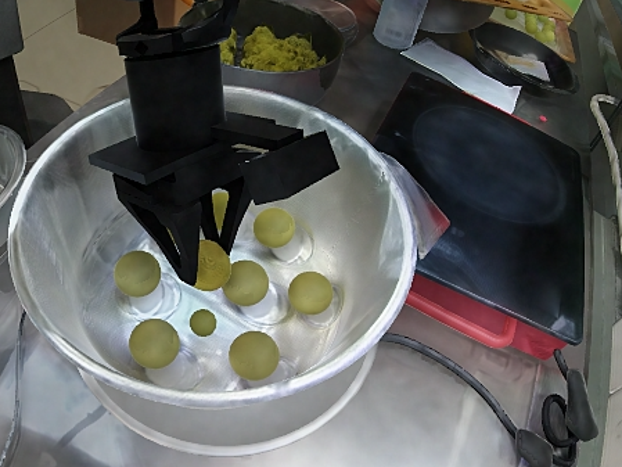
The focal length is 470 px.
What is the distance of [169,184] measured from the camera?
0.838 feet

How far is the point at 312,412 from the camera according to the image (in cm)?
35.1

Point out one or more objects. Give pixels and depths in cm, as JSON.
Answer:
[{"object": "dough ball", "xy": [215, 257], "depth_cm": 32.6}, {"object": "olive-yellow ball", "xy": [309, 284], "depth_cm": 34.2}]

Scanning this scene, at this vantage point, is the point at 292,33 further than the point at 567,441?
Yes

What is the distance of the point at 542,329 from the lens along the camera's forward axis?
39.8 centimetres

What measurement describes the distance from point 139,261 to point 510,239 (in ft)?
1.166

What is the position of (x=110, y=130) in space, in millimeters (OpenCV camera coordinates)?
(-150, -78, 328)

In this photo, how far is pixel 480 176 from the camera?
0.512m

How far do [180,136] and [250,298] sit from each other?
13.4 centimetres

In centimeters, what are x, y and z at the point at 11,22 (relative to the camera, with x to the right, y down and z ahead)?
(-51.2, -36.6, 64.6)

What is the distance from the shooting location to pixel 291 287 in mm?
348

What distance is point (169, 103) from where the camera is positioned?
0.806 feet

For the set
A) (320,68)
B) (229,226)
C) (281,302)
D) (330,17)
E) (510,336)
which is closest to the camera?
(229,226)

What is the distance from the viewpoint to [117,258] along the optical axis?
0.358 metres

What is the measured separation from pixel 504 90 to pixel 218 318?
676 millimetres

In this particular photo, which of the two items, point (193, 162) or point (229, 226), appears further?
point (229, 226)

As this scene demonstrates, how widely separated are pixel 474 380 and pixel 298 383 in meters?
0.259

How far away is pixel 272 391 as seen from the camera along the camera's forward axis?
212 millimetres
